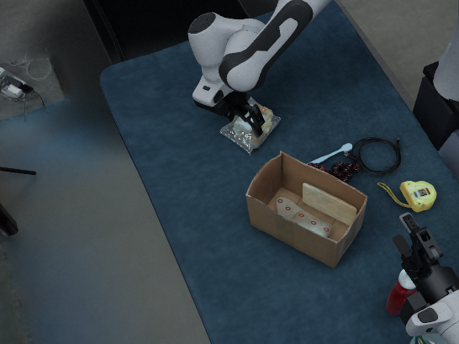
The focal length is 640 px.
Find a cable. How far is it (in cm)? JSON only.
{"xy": [398, 153], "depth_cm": 161.9}
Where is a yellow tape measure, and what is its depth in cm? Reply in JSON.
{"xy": [425, 196], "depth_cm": 152.7}
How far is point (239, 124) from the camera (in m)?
1.615
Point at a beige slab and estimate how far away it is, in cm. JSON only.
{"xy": [319, 198], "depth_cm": 148.7}
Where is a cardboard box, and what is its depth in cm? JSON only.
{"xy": [280, 172], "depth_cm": 151.8}
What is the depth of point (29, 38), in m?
2.858
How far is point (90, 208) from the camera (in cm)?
243.2
